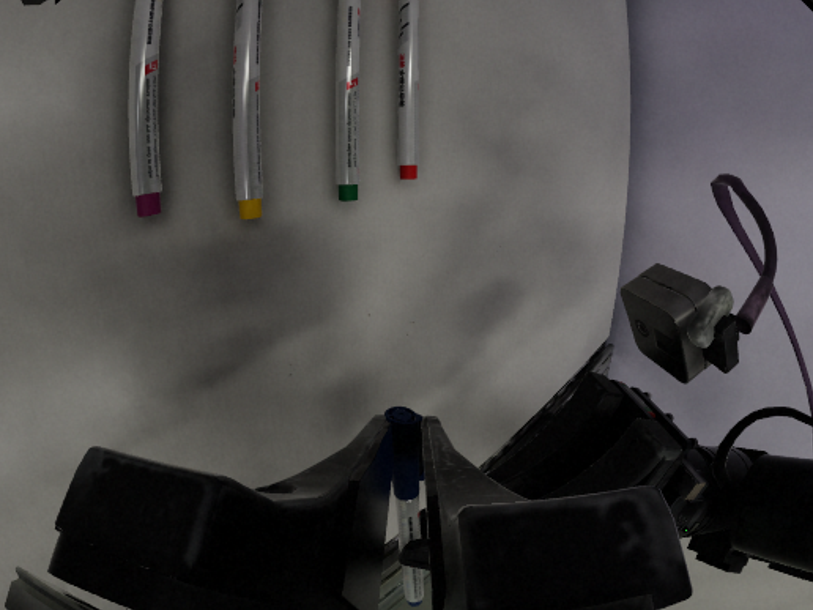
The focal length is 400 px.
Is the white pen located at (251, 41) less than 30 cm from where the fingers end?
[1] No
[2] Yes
2
